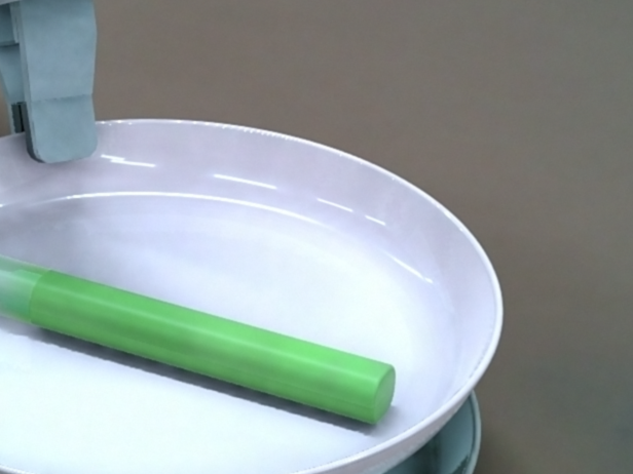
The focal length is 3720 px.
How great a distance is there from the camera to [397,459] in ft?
3.104

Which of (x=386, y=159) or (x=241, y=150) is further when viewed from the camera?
(x=386, y=159)

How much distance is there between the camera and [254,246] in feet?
3.434

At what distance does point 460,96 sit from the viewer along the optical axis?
1216mm

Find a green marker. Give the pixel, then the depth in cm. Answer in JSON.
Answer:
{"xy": [324, 383], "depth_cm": 97.0}

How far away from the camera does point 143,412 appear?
974mm

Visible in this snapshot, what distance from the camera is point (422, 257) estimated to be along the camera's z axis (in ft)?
3.398

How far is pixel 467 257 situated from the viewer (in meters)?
1.020

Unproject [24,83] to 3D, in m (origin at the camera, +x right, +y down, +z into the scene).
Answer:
(-0.083, -0.043, 1.048)

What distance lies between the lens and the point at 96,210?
1.061 m

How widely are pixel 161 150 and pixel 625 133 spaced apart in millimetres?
193

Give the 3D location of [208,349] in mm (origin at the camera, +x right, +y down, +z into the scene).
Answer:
(-29, 30, 981)

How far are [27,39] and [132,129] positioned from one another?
0.164 ft

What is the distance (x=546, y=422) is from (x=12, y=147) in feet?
0.560

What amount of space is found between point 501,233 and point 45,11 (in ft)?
0.594

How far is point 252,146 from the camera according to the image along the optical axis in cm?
106.7

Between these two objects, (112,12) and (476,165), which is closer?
(476,165)
